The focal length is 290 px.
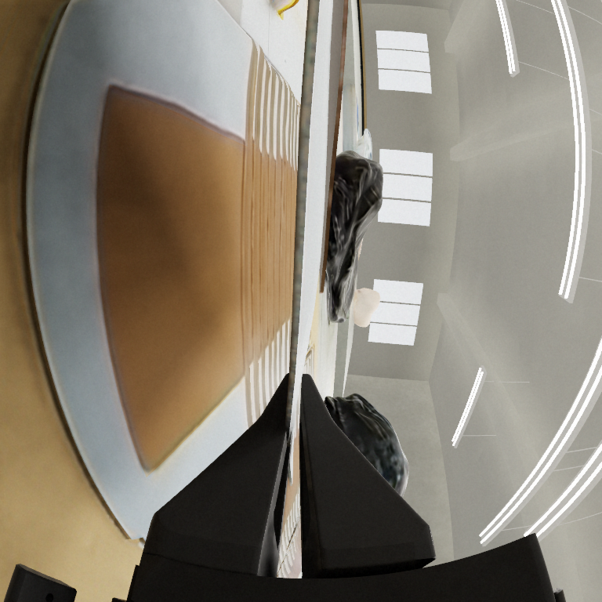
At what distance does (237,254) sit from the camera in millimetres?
231

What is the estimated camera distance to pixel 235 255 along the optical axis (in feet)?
0.75

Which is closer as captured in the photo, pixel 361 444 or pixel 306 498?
pixel 306 498

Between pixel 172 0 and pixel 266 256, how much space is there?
0.25 m

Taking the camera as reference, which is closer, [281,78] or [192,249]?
[192,249]

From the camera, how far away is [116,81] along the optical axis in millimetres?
89

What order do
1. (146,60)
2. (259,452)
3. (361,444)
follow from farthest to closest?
(361,444), (146,60), (259,452)

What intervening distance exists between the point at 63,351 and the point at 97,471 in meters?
0.06

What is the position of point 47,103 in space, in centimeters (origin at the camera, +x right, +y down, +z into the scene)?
(-9.2, -7.2, 6.0)

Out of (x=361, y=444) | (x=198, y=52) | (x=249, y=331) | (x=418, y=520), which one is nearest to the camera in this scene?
(x=418, y=520)

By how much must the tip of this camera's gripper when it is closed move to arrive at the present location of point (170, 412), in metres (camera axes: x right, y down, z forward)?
(-0.080, 0.037, 0.051)

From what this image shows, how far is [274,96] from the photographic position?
0.26 metres

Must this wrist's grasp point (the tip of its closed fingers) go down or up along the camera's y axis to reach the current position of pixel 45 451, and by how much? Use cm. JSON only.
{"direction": "down", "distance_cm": 3.0}

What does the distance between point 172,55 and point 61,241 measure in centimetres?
12.2

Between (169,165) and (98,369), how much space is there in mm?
113

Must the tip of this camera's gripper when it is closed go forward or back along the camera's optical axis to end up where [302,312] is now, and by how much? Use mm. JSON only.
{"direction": "back", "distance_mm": 62}

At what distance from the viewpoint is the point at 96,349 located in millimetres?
107

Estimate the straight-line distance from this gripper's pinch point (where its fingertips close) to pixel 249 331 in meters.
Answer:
0.17

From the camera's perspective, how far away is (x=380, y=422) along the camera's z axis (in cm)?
85.4

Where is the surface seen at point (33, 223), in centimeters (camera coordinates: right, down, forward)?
(-9.4, -2.7, 7.0)

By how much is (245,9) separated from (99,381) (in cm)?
32.9

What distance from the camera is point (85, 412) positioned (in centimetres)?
9.9

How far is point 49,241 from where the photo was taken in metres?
0.08

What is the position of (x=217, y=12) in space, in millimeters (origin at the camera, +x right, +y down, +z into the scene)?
(-61, -211, 135)

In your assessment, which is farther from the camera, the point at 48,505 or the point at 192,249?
the point at 192,249

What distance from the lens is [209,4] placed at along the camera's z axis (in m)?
0.12

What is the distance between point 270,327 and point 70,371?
24.4 cm
